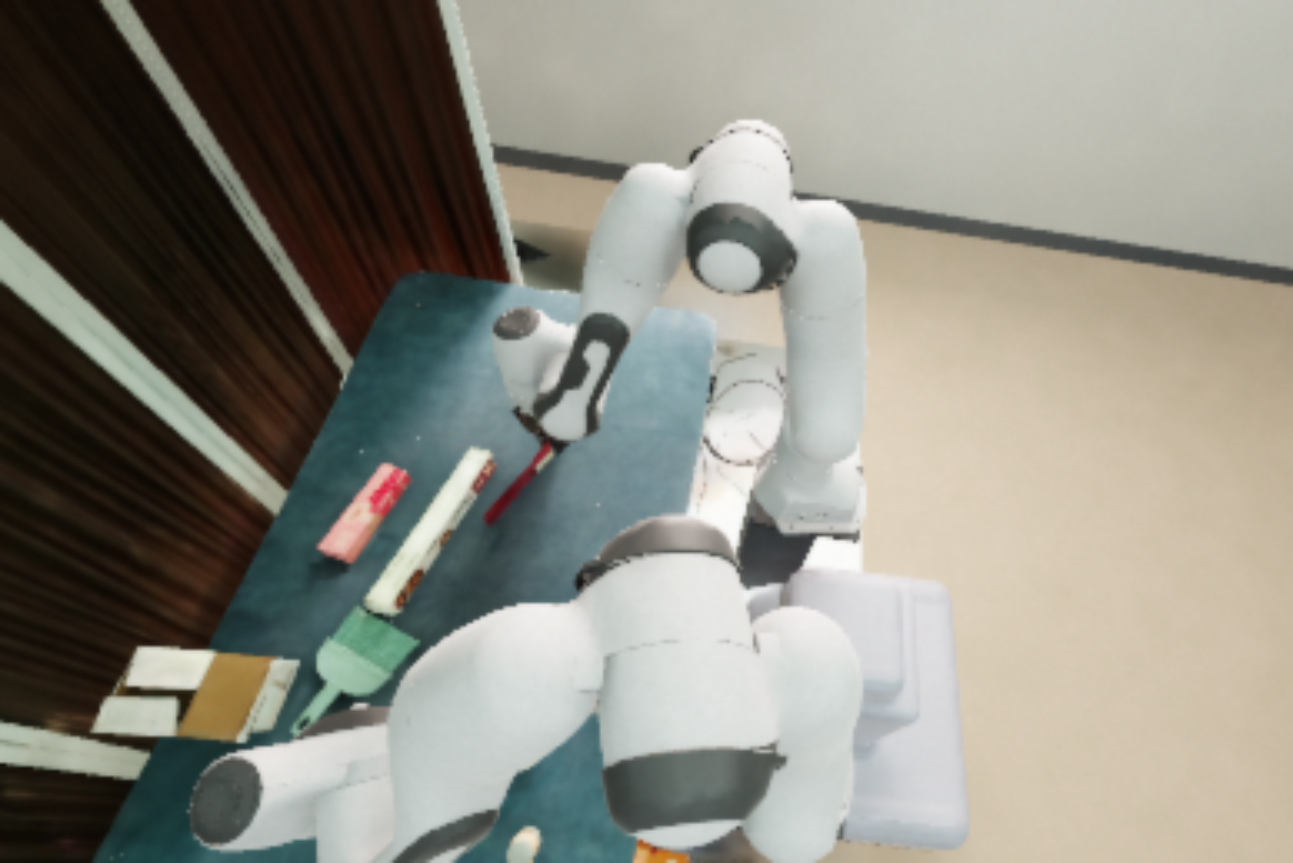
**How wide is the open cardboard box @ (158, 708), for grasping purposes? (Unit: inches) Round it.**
Approximately 4 inches.

